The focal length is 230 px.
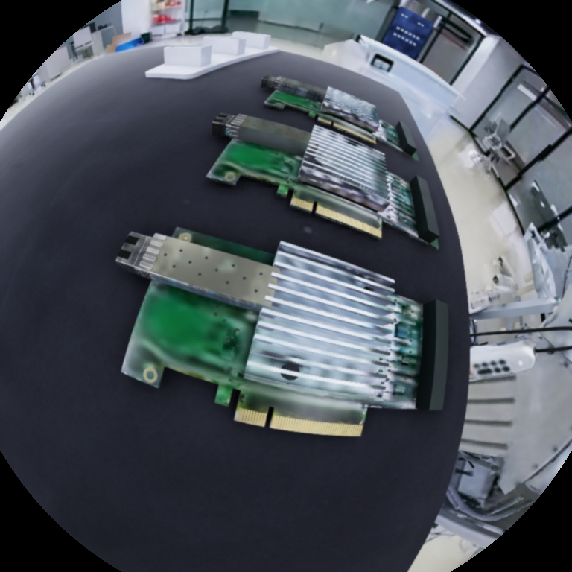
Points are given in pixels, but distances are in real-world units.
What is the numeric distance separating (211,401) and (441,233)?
0.554ft

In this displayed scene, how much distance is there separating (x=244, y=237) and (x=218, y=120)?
8.1cm

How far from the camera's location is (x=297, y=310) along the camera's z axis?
3.08 inches

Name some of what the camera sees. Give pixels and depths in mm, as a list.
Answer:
- network port card (370,195): 106 mm
- silver optical module (131,263): 69 mm

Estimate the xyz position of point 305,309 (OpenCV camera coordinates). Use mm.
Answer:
(7, 8, 76)

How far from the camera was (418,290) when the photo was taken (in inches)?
4.28

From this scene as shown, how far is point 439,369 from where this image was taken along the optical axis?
82mm

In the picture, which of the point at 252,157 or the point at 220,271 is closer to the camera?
the point at 220,271

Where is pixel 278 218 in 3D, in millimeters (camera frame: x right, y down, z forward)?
(-4, -32, 105)

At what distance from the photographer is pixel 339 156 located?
11.1 centimetres

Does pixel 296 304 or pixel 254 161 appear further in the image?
pixel 254 161

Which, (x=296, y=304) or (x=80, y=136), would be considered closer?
(x=296, y=304)

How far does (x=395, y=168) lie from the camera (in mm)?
146

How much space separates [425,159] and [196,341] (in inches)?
9.57

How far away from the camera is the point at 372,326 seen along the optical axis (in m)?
0.079

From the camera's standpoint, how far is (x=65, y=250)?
0.249 ft

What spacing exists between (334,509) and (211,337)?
93 millimetres

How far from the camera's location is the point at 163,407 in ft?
0.221
